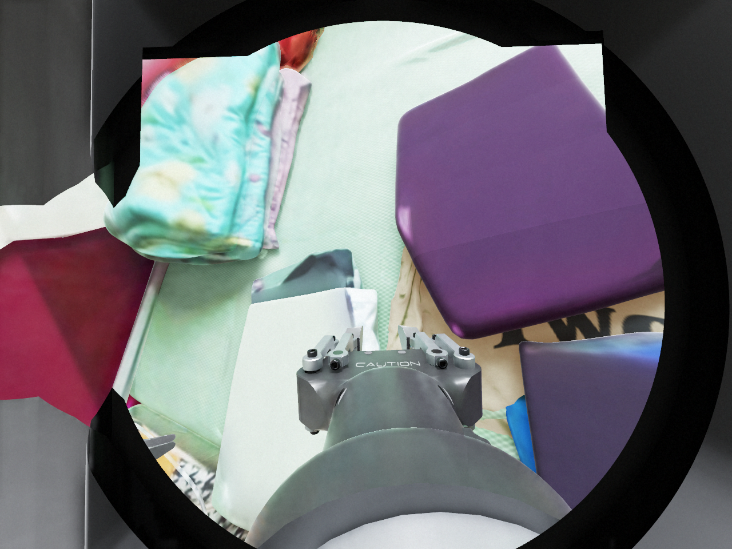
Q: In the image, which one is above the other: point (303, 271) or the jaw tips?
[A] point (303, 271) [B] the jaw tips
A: A
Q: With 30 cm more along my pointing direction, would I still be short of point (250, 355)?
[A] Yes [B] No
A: B
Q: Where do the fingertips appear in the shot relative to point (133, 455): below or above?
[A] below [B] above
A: B
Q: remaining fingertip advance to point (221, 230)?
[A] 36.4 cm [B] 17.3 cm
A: B
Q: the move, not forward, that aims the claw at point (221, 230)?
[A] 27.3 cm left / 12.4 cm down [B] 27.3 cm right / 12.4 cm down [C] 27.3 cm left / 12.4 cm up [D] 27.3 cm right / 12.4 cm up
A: C
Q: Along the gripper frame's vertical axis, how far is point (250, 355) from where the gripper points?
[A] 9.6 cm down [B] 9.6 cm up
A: A
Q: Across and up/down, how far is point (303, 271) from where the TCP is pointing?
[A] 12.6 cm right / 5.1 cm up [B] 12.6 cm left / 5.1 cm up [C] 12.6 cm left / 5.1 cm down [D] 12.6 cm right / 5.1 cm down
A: B
